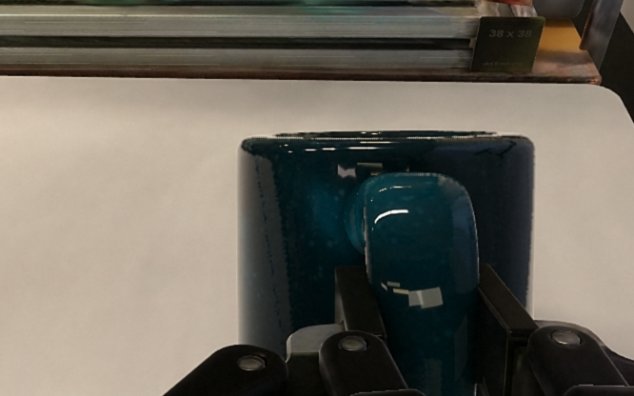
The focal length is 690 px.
Question: Along the viewing direction, how far away is point (539,302)? Answer in millimetres. Digits only.
Answer: 314

Question: Along the viewing direction, how far away is point (559,227)? Answer in millimetres. Digits only.
Answer: 349

Question: Along the viewing direction, how far away is point (367,198)? Answer in millimetres. Digits only.
Answer: 160

Question: Along the viewing direction, how far away is point (260,99)? Answer in millimetres. Digits only.
Answer: 426

Question: Along the viewing direction, how far away is point (361,110)? Answer in millimetres. Digits only.
Answer: 419

Question: Along the viewing direction, how far away is point (186,167)? Answer in millimetres. Digits only.
Answer: 378

Question: Say the depth of point (516,247). Answer in millimetres. Digits only.
Answer: 200

